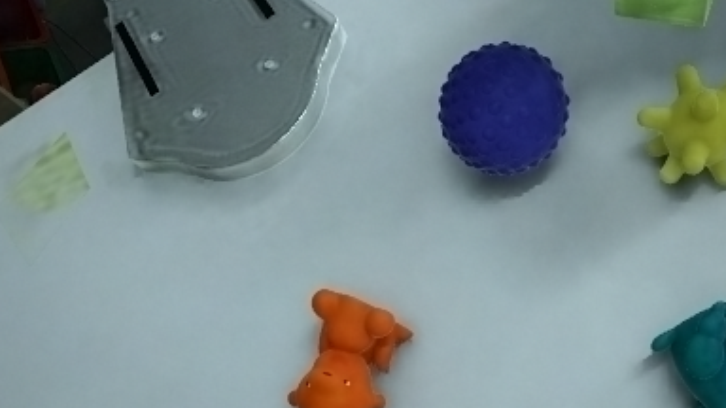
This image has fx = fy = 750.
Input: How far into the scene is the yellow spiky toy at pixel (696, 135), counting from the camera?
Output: I'd say 437 millimeters.
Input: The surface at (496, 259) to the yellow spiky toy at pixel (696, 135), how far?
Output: Estimated: 147 millimeters.
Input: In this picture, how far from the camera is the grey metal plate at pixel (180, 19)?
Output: Somewhere near 661 millimeters.
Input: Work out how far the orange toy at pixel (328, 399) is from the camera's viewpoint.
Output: The orange toy at pixel (328, 399) sits about 453 millimeters away.
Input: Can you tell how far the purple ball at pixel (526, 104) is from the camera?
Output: Looks like 452 millimeters.
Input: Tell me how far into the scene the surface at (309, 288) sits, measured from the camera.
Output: I'd estimate 532 millimeters.
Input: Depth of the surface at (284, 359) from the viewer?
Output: Maybe 513 millimeters.
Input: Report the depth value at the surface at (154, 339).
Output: Estimated at 555 millimeters.
